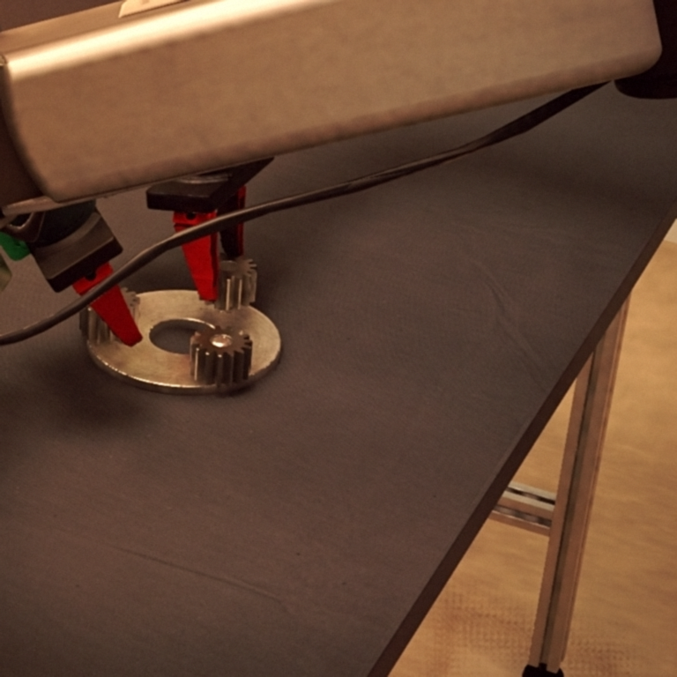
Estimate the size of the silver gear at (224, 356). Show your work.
True size ≈ 4.2 cm
Edges: (189, 354), (251, 358)
Apparent size = √((251 - 189)² + (358 - 354)²) = 62 px
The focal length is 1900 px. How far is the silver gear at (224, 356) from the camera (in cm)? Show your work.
Distance = focal length × true size / apparent size = 1900 × 4.2 / 62 = 128.7 cm
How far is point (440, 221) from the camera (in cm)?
156.9
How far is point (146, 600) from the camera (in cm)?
109.9
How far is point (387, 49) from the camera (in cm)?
81.3
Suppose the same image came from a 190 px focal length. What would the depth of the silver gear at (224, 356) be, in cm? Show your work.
Distance = focal length × true size / apparent size = 190 × 4.2 / 62 = 12.9 cm
